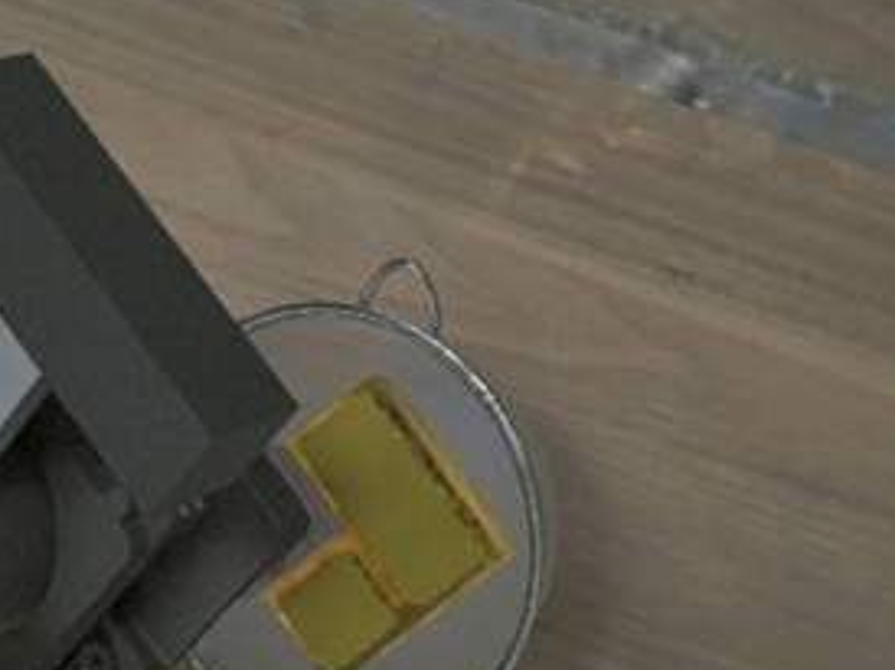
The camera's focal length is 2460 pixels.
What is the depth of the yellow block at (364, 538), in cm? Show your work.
True span ≈ 6.5 cm
Edge pixels: (291, 439), (427, 622)
Span in pixels = √((427 - 291)² + (622 - 439)²) = 228 px
Depth = focal length × true span / span in pixels = 2460 × 6.5 / 228 = 70.1 cm
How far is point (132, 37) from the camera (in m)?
0.812
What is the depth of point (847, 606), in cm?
73.4
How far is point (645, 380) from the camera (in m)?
0.762
